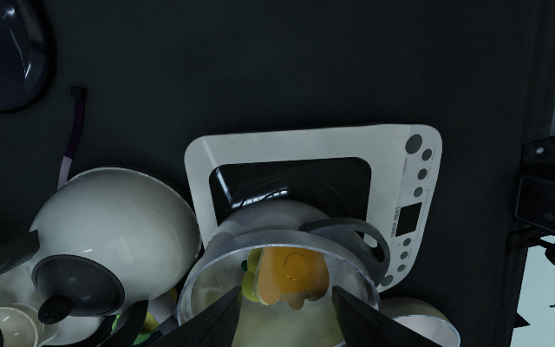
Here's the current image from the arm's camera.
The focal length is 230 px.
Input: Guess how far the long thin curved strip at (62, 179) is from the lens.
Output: 19.4 cm.
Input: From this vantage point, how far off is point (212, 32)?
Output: 15.2 cm.
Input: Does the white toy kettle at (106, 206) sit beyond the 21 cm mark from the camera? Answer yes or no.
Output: No.
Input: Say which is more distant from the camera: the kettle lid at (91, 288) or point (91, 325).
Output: Point (91, 325).
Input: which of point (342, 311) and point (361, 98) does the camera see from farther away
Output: Point (361, 98).
